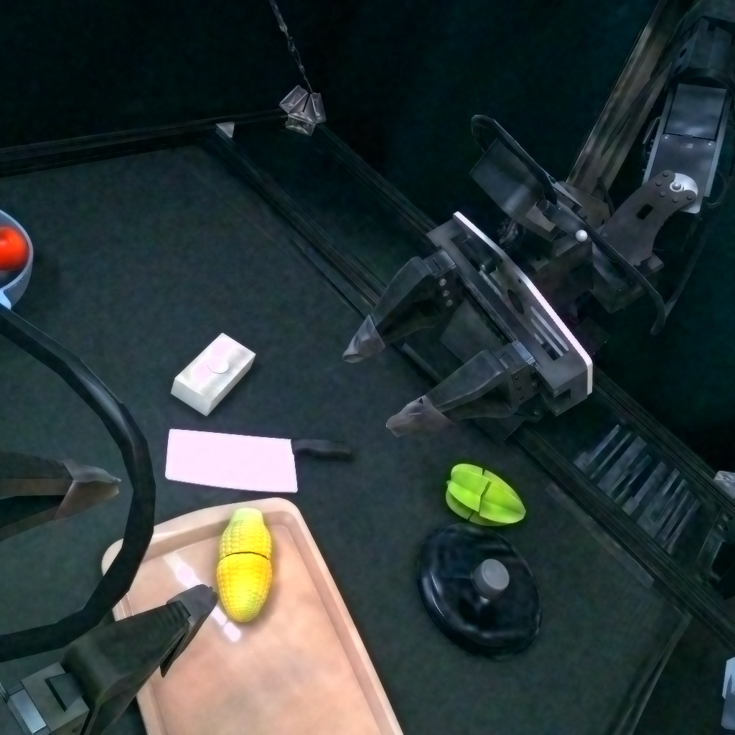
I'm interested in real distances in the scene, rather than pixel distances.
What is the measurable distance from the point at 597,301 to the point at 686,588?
1.249 feet

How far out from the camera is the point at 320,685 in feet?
1.47

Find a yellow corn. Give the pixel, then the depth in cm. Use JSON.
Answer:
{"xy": [243, 530], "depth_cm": 46.2}

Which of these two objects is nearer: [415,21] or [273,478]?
[273,478]

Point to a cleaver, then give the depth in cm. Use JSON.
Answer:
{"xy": [271, 455], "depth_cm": 55.0}

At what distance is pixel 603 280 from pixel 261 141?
1.954 ft

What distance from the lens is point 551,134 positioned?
768 millimetres

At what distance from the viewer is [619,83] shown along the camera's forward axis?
59.7 centimetres

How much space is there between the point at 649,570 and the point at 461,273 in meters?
0.39

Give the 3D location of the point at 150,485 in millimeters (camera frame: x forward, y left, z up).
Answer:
(126, 41, -22)

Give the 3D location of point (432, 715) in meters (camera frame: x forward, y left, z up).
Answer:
(0.468, -0.046, -0.245)

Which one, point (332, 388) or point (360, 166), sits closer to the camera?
point (332, 388)

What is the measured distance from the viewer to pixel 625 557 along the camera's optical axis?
0.64 meters

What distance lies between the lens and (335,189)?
867 mm

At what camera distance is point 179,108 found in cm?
78.8

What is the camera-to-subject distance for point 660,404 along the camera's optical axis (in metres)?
0.82

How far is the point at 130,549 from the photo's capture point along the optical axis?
0.13 m

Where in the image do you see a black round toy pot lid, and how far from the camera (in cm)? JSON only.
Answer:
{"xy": [484, 604], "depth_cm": 52.5}

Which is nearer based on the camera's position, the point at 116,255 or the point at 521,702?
the point at 521,702

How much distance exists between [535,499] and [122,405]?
569 mm

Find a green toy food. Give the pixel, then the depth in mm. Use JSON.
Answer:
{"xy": [466, 493], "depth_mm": 571}
